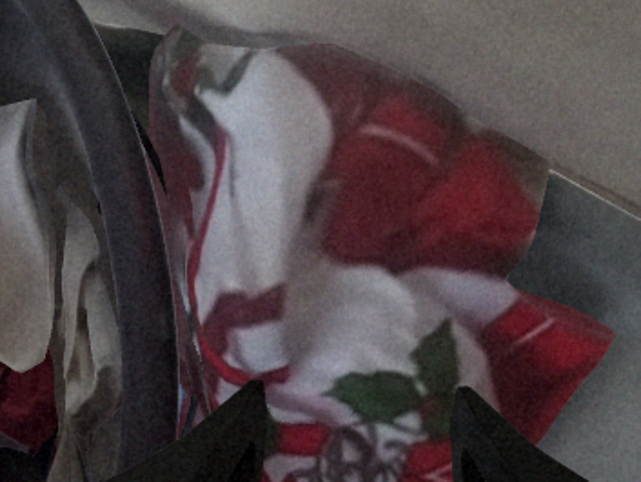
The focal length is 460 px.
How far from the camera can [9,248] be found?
0.575 feet

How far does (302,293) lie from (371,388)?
3.8 cm

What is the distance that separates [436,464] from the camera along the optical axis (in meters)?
0.119

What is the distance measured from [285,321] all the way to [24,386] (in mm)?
218

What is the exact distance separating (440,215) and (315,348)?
0.046m

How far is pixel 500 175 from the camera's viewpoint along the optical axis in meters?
0.115

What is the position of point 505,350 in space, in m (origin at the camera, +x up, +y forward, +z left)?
(-0.032, 0.124, -0.054)

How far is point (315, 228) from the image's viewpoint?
105mm

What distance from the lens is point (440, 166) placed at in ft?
0.373

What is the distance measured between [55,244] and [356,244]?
0.141 m

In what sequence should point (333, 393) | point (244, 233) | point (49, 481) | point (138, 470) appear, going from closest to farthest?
point (138, 470) → point (244, 233) → point (333, 393) → point (49, 481)

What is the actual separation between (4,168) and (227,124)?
0.119 m

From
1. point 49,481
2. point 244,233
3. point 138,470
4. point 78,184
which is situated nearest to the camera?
point 138,470

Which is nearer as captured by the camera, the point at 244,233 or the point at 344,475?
the point at 244,233

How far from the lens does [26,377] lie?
224mm

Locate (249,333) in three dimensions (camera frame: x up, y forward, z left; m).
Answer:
(-0.020, 0.100, 0.016)

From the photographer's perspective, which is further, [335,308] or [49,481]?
[49,481]

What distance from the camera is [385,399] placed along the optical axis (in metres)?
0.121

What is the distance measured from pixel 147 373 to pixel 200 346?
0.017 m

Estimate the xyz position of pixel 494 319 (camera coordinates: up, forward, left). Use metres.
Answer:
(-0.022, 0.120, -0.048)

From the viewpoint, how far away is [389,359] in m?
0.116

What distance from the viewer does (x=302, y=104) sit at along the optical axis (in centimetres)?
10.4

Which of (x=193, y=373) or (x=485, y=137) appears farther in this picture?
(x=193, y=373)
